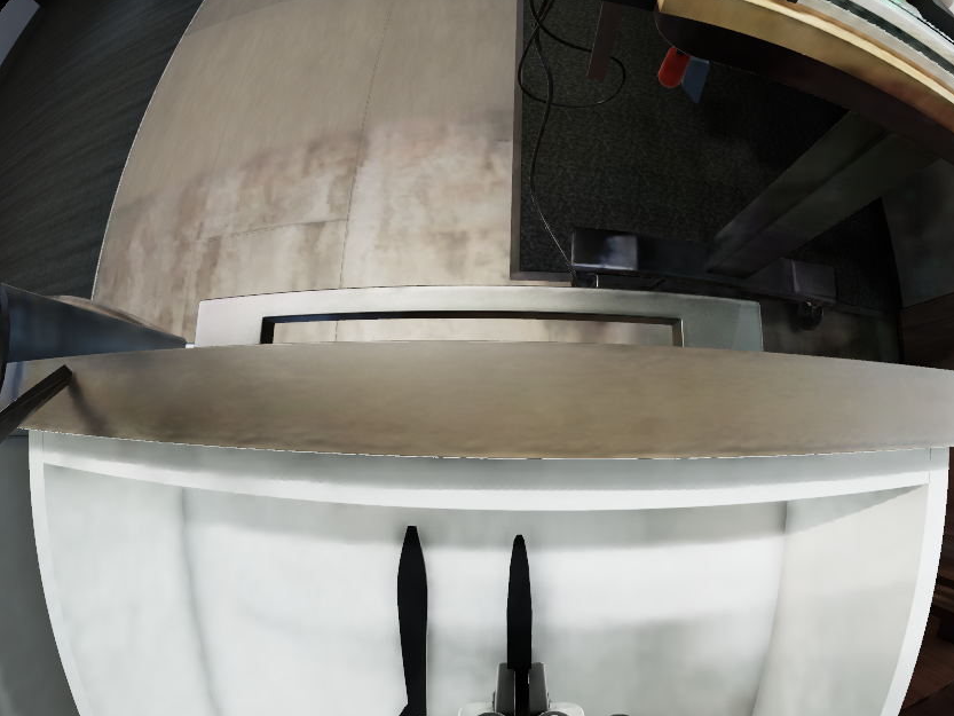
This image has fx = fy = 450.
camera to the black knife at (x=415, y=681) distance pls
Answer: It's 0.170 m away.
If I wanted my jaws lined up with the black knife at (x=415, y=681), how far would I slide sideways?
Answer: I'd say 0.047 m to the left.
